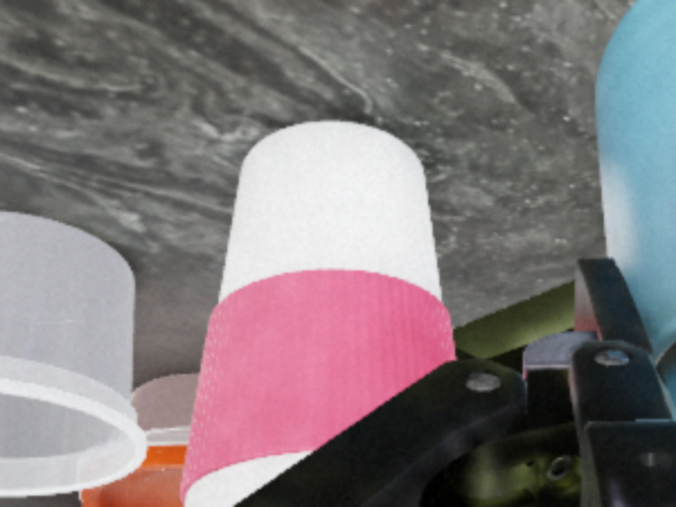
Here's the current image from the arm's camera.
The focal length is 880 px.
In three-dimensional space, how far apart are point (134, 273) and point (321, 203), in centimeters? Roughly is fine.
Around 14 cm.
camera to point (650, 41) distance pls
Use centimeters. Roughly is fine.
Around 16 cm.
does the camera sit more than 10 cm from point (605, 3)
Yes.
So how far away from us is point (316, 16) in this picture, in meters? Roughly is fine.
Around 0.27 m.
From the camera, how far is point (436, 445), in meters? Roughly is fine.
Around 0.11 m.
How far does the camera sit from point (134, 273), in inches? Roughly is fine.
Around 16 in.
